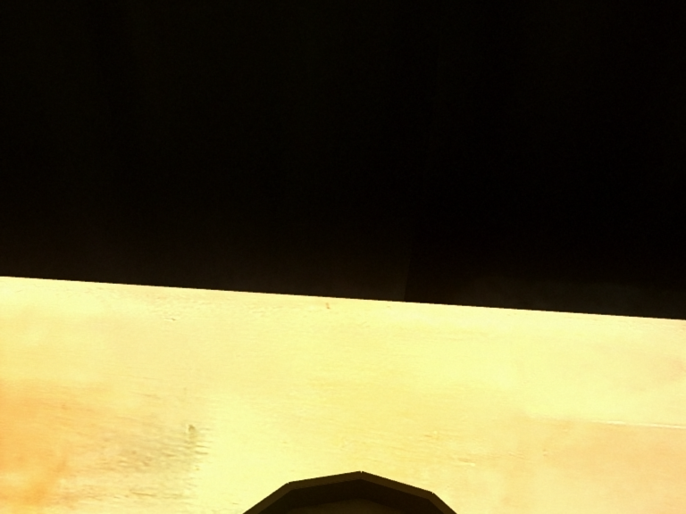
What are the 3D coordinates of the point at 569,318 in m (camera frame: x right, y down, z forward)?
(0.118, 0.032, 0.400)

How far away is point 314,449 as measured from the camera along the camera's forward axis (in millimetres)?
332

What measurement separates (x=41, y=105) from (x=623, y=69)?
1.566 ft

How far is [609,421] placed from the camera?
34.7 cm

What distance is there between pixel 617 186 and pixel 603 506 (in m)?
0.40

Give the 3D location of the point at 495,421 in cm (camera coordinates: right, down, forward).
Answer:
(6.8, 7.4, 34.6)

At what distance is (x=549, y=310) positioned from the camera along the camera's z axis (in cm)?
75.7

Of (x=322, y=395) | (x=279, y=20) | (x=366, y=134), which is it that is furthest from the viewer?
(x=366, y=134)

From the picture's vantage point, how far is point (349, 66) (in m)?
0.57

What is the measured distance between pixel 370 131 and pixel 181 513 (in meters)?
0.36

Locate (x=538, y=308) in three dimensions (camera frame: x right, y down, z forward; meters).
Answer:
(0.193, 0.051, 0.760)

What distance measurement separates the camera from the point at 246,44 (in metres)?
0.57

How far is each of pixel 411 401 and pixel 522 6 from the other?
0.36 m

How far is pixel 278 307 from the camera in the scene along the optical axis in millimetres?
402

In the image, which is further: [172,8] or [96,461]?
[172,8]

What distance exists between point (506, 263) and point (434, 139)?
143 mm

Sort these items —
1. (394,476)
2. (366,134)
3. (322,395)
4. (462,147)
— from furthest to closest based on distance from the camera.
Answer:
(462,147), (366,134), (322,395), (394,476)

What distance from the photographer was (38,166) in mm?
696

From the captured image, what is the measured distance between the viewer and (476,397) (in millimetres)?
356

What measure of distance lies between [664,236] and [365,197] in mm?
271

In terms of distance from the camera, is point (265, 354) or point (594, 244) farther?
point (594, 244)

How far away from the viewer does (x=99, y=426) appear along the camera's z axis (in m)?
0.34

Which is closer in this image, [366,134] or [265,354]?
[265,354]
